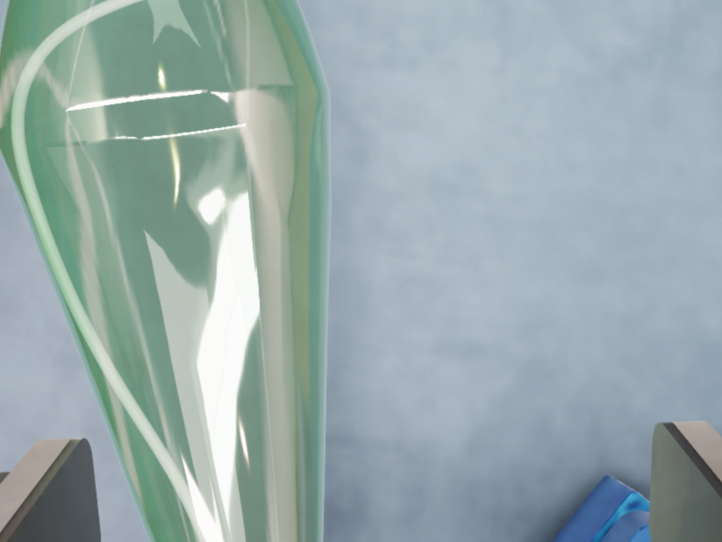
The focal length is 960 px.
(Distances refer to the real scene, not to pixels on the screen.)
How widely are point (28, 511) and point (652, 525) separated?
0.298ft

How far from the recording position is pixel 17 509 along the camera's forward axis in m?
0.120

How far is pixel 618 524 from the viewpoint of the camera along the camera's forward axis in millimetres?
291

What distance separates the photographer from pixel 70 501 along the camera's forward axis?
0.135 metres

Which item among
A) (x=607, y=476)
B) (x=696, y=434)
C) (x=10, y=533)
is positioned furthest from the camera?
(x=607, y=476)

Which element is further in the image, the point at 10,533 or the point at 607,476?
the point at 607,476

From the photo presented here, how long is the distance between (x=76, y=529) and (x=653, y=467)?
86mm

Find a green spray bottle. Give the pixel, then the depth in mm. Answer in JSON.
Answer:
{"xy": [123, 100], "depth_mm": 247}

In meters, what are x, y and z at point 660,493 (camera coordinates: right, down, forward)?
(0.044, 0.033, 0.142)

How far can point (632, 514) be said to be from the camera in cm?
29.1

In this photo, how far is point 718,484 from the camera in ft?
0.395

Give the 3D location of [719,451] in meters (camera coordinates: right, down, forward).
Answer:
(0.049, 0.024, 0.130)

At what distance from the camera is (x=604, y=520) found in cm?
29.8

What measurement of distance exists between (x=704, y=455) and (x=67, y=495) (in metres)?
0.088

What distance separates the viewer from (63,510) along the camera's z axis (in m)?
0.132

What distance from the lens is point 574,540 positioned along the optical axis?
0.310m

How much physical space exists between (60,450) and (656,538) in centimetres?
8.9

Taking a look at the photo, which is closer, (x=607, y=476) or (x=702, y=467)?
(x=702, y=467)
